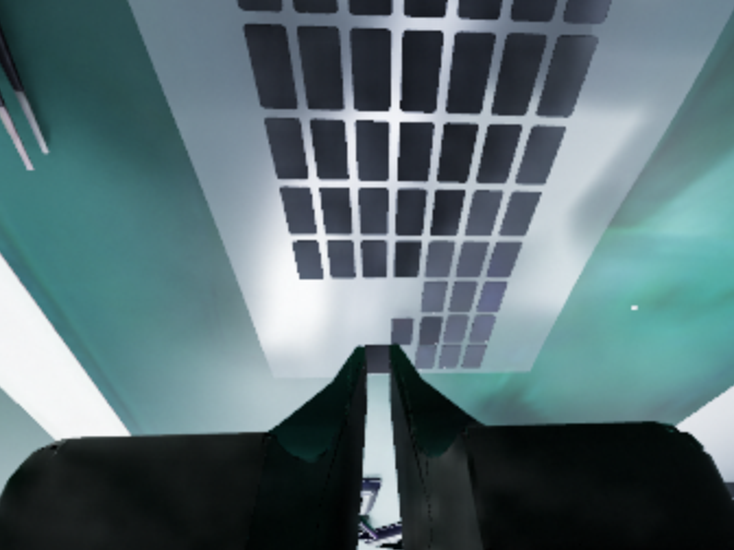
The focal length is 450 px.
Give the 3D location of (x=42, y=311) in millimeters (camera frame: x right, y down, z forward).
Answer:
(-113, 13, 170)

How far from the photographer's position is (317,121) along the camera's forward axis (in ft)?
0.355

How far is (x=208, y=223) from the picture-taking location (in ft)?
0.455

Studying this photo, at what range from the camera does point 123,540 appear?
0.032 metres

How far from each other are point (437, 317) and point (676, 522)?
0.137 m

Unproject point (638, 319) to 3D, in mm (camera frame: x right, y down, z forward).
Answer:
(112, 18, 171)

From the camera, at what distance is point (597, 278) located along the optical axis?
153 millimetres

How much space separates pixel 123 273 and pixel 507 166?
0.126 metres

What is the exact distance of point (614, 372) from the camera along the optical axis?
20.1 centimetres

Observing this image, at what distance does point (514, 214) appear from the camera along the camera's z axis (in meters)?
0.128

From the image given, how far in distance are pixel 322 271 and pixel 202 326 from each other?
0.059m

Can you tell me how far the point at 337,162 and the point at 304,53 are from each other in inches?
1.08

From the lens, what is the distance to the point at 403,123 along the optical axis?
107 mm

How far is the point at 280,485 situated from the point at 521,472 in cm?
2.1

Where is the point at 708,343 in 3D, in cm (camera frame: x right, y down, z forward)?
(15.3, 3.1, 18.3)

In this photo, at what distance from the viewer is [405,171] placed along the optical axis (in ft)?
0.387

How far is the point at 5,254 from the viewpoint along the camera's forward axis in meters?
0.150
